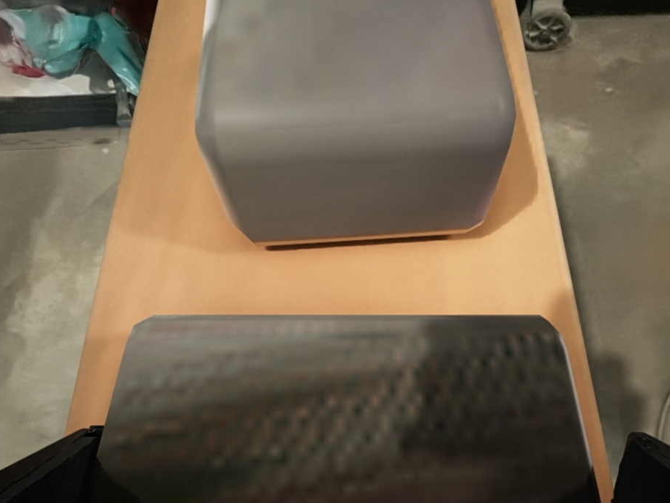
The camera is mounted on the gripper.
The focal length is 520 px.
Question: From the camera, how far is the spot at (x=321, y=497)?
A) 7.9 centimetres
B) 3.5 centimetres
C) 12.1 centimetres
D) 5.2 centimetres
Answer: A) 7.9 centimetres

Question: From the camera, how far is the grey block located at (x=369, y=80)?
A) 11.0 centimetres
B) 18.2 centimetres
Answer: A) 11.0 centimetres

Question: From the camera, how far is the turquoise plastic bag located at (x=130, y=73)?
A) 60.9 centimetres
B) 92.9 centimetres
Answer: B) 92.9 centimetres

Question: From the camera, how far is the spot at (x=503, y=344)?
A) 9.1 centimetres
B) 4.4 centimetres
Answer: A) 9.1 centimetres

